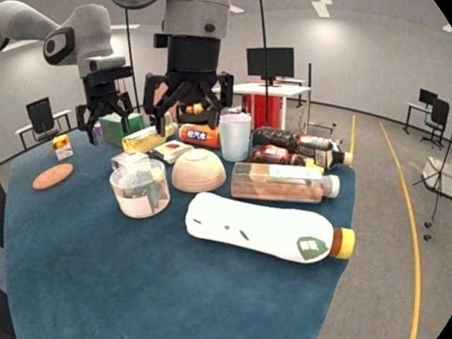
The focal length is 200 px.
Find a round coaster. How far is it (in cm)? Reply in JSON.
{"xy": [50, 177], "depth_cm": 48.4}
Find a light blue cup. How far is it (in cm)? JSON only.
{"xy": [235, 131], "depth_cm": 43.8}
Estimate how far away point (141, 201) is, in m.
0.312
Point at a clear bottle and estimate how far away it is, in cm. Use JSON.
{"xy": [313, 191], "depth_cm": 29.3}
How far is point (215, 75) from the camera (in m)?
0.278
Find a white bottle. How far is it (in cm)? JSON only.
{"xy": [306, 228], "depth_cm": 19.6}
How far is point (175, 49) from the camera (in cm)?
22.2
